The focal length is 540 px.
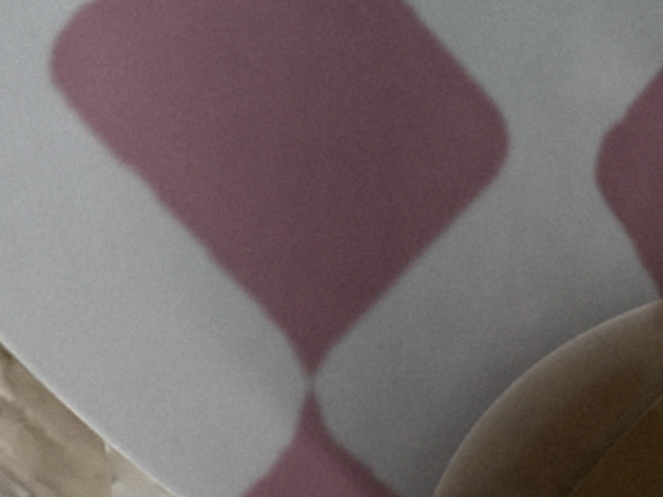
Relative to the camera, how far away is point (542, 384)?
6.9 centimetres

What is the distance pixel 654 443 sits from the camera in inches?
4.39

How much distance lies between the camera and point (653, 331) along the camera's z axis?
0.058 m

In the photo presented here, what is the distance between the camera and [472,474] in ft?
0.214

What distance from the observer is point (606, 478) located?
4.36 inches

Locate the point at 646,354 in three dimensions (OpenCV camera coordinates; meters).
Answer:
(0.036, 0.012, 0.053)

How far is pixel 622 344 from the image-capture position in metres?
0.060

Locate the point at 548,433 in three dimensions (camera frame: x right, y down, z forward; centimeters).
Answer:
(2.4, 2.1, 5.5)

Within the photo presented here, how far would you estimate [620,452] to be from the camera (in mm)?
110

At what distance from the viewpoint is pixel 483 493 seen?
2.30 inches

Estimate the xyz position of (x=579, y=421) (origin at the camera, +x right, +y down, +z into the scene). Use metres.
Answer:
(0.027, 0.019, 0.052)

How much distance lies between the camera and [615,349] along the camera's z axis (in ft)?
0.198
